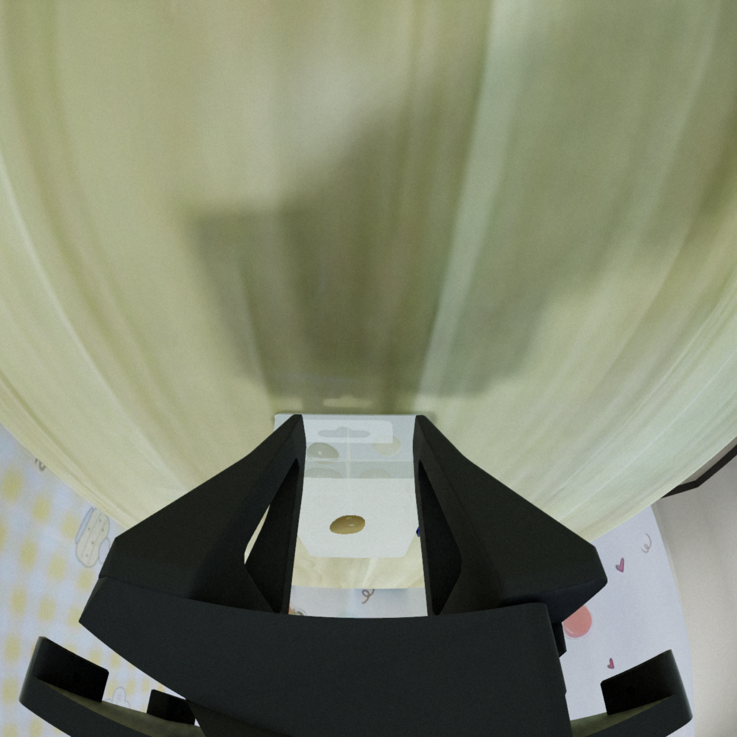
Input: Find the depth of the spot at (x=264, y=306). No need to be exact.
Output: 10cm
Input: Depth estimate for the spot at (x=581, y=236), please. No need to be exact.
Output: 8cm
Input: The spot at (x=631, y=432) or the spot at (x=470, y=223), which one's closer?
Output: the spot at (x=470, y=223)
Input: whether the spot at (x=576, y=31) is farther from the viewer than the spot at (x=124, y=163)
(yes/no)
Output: no
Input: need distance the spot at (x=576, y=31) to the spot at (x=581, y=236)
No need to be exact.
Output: 6cm
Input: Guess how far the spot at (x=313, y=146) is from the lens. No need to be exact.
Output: 7cm
